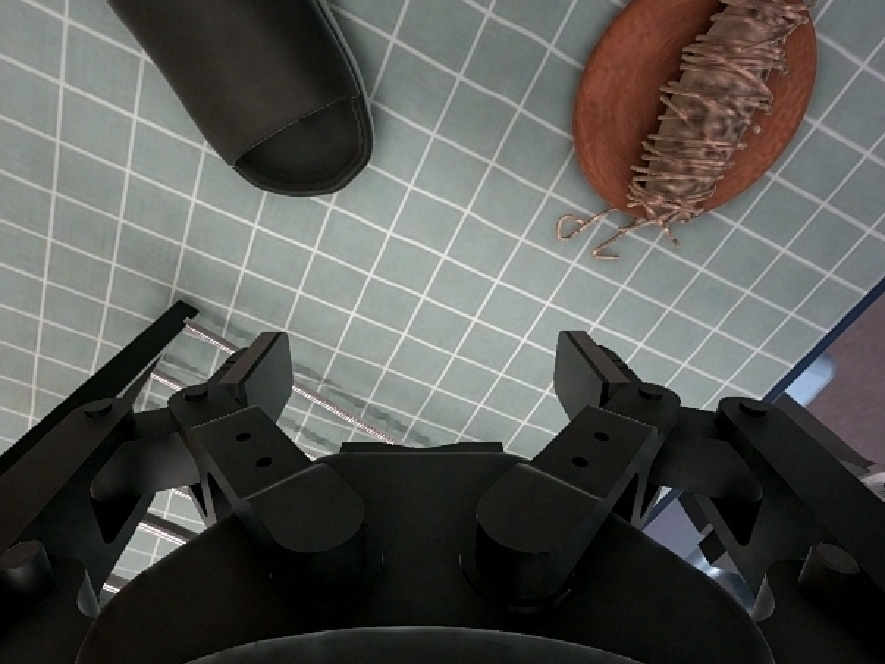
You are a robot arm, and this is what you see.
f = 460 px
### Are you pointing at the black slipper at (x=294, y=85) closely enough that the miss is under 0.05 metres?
No

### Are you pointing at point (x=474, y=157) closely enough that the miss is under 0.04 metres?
No

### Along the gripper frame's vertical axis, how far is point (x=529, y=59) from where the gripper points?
11.6 centimetres up

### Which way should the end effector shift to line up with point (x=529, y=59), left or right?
Right

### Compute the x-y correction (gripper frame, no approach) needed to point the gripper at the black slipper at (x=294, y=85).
7.3 centimetres left, 9.5 centimetres up

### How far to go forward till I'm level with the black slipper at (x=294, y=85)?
~15.1 centimetres

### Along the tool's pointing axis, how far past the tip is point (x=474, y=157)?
~20.8 centimetres

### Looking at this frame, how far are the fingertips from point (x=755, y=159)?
~31.1 centimetres

